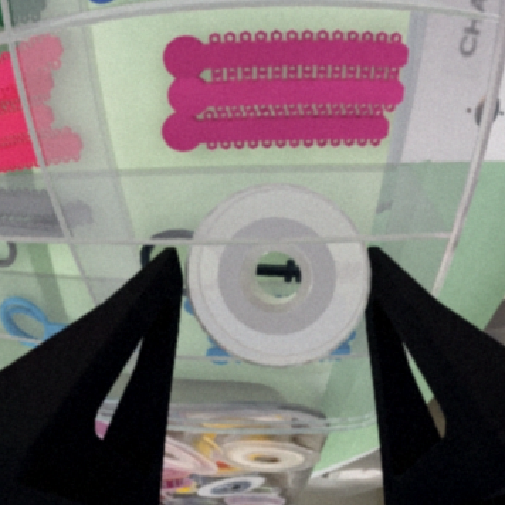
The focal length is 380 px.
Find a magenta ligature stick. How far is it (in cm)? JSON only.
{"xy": [186, 61], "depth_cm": 8.6}
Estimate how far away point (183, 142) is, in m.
0.098
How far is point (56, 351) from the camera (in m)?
0.056
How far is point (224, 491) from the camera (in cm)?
24.0
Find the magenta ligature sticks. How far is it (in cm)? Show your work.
Position in the image: (278, 91)
Edges: (167, 95), (404, 90)
Size in pixels = sqrt((404 - 167)^2 + (95 - 90)^2) = 237 px
Actual size ≈ 5.9 cm
Distance from the camera = focal length * actual size / size in pixels = 380 * 5.9 / 237 = 9.5 cm
